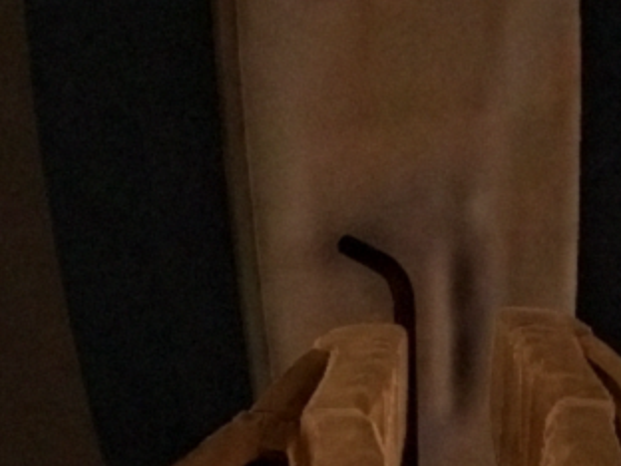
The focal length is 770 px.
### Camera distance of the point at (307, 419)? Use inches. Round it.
4 in.

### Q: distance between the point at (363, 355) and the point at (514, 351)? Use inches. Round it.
1 in.

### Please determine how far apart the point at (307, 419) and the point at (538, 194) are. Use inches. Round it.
8 in.

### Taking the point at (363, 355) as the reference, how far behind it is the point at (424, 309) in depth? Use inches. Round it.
6 in.

